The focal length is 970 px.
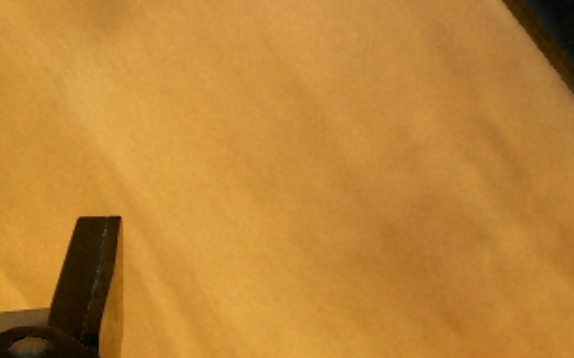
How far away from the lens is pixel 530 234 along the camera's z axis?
302 millimetres

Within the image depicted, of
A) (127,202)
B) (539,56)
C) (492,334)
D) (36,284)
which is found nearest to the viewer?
(539,56)

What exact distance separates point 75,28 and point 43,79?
0.025 meters

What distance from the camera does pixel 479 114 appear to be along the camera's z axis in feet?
0.972

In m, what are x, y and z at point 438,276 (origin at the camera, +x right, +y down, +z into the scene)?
(0.048, 0.031, 0.317)

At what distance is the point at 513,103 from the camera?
0.956ft

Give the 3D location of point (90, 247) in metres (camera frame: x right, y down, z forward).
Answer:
(-0.029, 0.010, 0.142)

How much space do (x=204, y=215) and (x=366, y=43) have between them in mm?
87

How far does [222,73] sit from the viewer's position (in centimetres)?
32.3

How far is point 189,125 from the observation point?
33.4 cm

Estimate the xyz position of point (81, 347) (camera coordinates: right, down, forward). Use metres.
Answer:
(-0.024, 0.019, 0.111)

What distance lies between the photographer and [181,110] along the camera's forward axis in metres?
0.333

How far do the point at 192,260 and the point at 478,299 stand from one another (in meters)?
0.101

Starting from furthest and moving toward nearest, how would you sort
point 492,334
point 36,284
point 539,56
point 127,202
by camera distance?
point 36,284 → point 127,202 → point 492,334 → point 539,56

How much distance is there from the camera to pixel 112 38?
0.335 m

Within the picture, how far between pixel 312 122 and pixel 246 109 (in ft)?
0.076

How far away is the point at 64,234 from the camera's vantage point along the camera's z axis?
369mm

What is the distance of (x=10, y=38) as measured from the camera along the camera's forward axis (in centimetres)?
35.1

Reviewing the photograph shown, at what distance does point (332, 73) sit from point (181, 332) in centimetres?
11.8

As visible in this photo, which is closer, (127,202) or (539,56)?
(539,56)

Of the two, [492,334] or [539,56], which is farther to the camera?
[492,334]

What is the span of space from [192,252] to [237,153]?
0.142 ft
